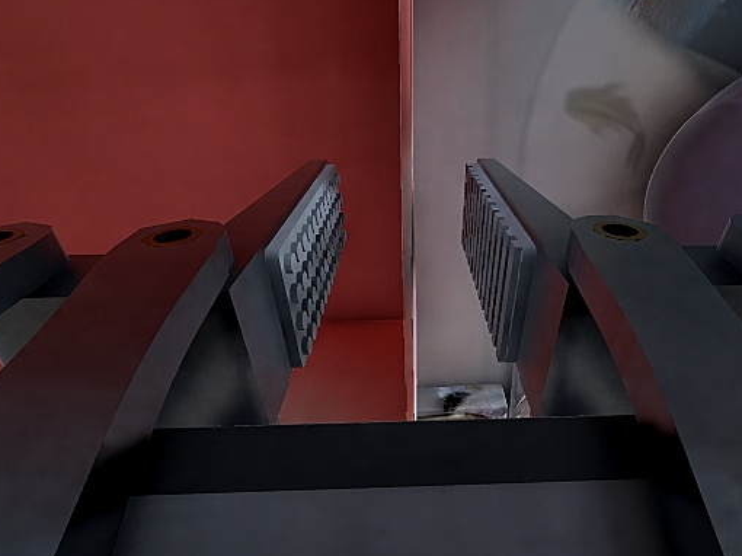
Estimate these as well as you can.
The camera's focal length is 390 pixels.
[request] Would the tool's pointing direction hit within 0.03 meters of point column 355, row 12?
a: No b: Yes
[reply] a
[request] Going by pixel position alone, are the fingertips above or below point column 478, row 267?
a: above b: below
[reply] a
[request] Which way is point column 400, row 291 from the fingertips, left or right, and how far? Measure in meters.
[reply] left 0.004 meters
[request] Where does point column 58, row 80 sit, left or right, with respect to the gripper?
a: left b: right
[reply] a
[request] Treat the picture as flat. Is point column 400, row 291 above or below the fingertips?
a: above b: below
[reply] b
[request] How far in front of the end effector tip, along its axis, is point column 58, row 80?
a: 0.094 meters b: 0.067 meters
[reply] a
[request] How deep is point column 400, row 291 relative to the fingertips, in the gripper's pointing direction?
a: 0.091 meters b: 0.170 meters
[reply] a
